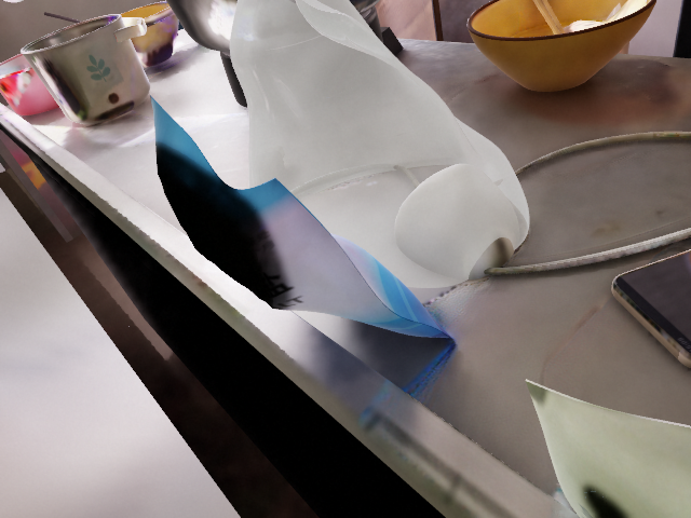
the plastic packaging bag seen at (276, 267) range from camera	8.0 inches
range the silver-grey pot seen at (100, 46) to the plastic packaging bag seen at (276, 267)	31.4 inches
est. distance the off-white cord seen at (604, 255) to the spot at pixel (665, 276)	1.6 inches
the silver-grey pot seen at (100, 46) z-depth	32.2 inches
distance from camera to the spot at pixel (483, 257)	14.3 inches
